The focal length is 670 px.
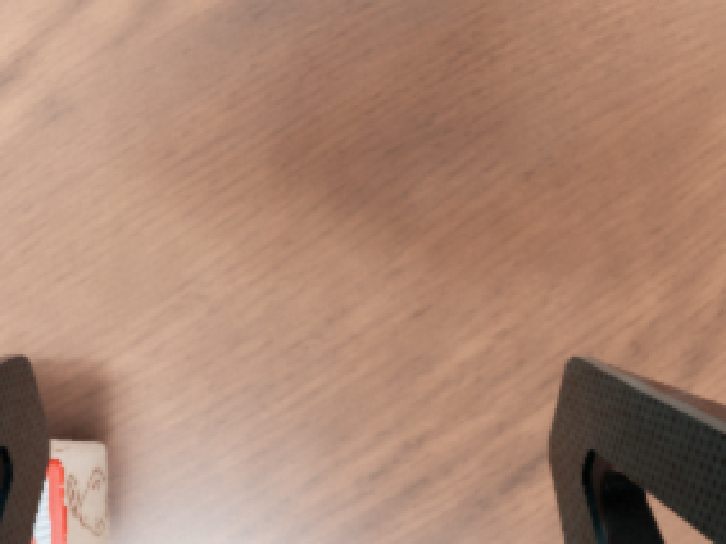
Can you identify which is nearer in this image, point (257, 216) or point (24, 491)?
point (24, 491)

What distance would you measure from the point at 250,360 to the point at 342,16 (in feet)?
0.327

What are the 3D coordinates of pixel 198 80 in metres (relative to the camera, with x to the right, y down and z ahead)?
(-0.046, -0.054, 0.179)

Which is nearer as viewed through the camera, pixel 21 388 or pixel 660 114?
pixel 21 388

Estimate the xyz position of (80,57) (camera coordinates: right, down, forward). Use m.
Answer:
(-0.083, -0.064, 0.180)

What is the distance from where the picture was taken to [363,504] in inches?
6.64

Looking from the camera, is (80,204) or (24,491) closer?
(24,491)

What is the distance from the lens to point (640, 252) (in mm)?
177

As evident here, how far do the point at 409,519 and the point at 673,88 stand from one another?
14.6 centimetres

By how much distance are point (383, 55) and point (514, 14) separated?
41 millimetres

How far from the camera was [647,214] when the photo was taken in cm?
17.8

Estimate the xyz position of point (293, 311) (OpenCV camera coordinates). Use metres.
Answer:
(-0.018, 0.010, 0.173)

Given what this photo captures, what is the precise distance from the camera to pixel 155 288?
0.569 ft

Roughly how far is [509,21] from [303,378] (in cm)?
11.6

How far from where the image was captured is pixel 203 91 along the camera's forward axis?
179mm

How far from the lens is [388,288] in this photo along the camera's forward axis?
0.174m

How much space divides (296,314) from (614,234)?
0.090 meters

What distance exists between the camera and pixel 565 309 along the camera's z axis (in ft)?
0.573

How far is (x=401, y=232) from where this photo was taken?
17.6cm

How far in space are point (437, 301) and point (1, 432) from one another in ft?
0.405

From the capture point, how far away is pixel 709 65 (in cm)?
18.3
